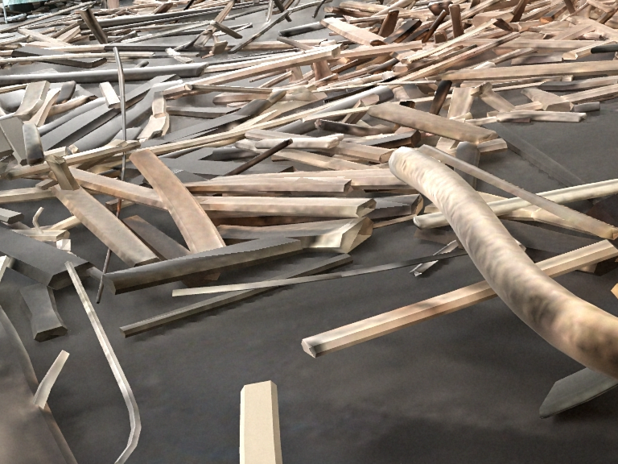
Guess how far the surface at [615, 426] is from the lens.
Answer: 175 mm.
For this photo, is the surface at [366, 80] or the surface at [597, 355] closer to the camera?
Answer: The surface at [597, 355].
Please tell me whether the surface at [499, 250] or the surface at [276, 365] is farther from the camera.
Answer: The surface at [276, 365].
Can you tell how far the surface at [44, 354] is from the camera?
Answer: 245 mm.
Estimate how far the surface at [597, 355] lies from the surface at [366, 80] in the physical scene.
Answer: 339 mm.
